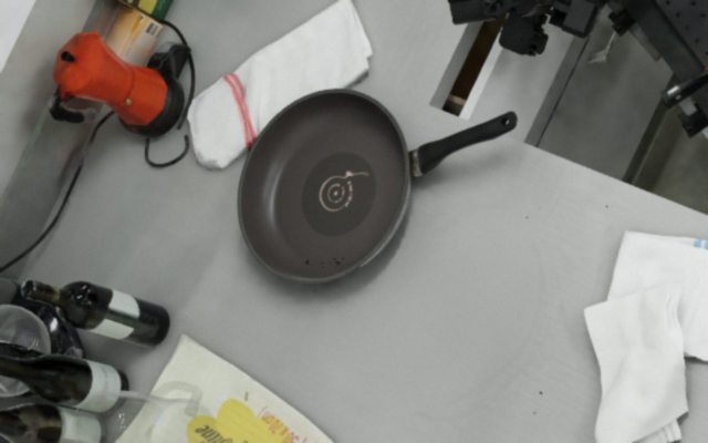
Before I do anything, I need to know how wide the wine bottle @ (90, 308) is. 0.07 meters
Report the depth value at the wine bottle @ (90, 308). 2.12 meters
how far between the wine bottle @ (90, 308) and the red moka pot @ (121, 80) 0.39 meters
